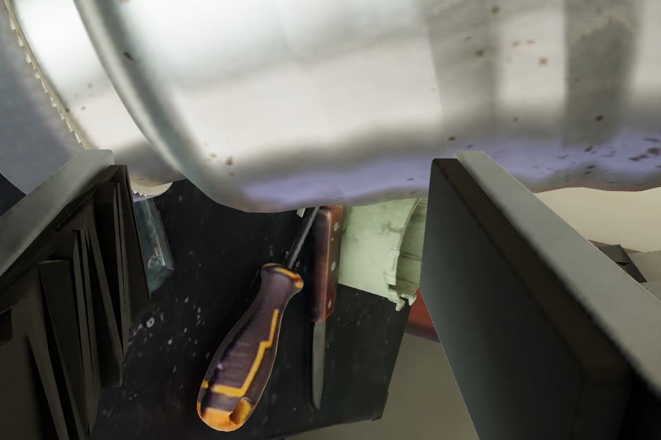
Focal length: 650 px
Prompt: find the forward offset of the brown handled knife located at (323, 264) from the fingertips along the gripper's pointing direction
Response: 38.6 cm

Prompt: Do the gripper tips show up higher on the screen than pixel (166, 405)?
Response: yes

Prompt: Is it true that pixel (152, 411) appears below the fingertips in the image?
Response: yes

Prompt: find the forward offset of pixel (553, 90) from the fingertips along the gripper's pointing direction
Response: 4.7 cm

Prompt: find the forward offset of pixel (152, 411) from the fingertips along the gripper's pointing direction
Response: 22.6 cm

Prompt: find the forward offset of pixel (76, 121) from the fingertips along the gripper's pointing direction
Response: 7.9 cm

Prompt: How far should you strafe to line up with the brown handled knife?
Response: right 2.8 cm

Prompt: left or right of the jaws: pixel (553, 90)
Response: right

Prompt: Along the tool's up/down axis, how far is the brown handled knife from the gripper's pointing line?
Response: down 19.2 cm

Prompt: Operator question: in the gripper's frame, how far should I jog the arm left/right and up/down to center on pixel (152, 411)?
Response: left 8.0 cm, down 20.9 cm

